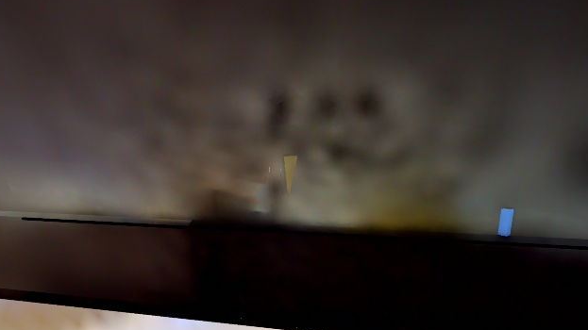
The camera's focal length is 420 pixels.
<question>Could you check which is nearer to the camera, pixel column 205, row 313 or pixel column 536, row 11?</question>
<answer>Between pixel column 205, row 313 and pixel column 536, row 11, the one that comes first in depth is pixel column 536, row 11.</answer>
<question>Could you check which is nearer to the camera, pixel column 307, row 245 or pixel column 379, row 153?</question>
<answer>Between pixel column 307, row 245 and pixel column 379, row 153, the one that comes first in depth is pixel column 379, row 153.</answer>
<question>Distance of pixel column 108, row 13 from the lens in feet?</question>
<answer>From the look of it, pixel column 108, row 13 is 6.9 feet from the camera.</answer>
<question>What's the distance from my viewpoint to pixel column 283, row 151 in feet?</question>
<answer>From the look of it, pixel column 283, row 151 is 7.3 feet from the camera.</answer>
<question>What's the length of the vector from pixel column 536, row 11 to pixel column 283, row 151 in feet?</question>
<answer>A straight line from pixel column 536, row 11 to pixel column 283, row 151 would be 4.2 feet long.</answer>
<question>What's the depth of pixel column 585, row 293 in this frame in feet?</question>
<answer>The distance between the camera and pixel column 585, row 293 comes out to 7.1 feet.</answer>
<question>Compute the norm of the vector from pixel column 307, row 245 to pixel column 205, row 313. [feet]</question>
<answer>The distance separating pixel column 307, row 245 and pixel column 205, row 313 is roughly 3.0 feet.</answer>
